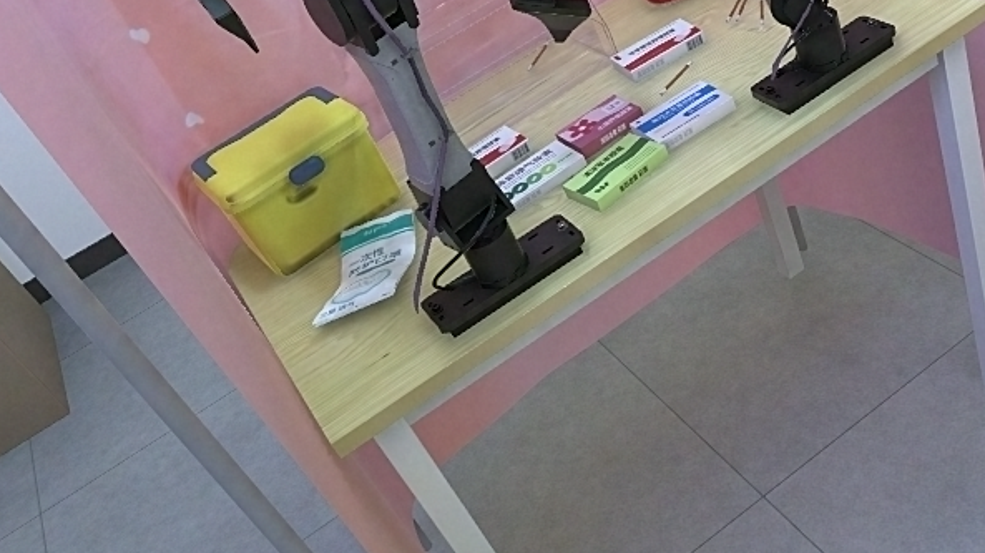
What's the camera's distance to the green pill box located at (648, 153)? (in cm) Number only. 134
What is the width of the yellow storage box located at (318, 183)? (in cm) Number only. 21
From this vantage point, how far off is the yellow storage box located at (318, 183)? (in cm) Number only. 141
